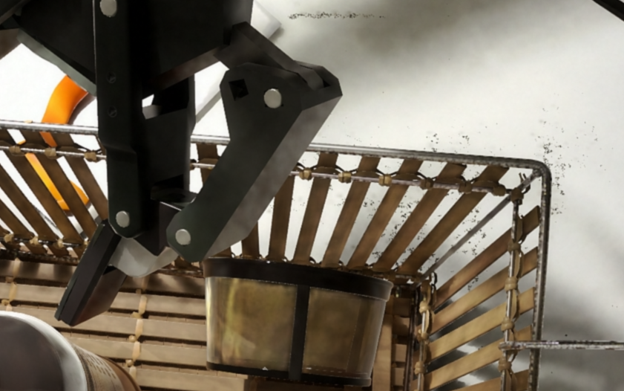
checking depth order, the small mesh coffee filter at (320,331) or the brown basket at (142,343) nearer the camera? The small mesh coffee filter.
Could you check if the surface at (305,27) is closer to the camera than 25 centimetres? No.
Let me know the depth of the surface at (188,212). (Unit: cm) Roughly 27.5 centimetres.
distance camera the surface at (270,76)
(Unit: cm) Roughly 25.7 centimetres.
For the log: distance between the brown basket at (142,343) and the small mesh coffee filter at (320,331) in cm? Roughly 12.7 centimetres.
